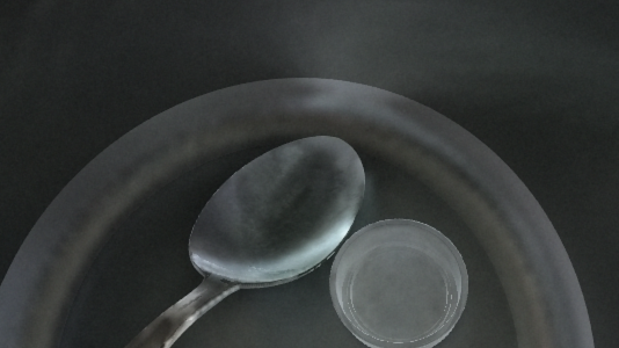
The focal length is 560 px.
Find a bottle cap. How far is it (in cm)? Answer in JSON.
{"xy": [384, 282], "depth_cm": 12.9}
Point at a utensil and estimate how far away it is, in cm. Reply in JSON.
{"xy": [281, 193], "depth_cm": 14.0}
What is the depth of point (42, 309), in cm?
14.5
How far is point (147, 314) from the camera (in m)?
0.14
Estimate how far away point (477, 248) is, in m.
0.13
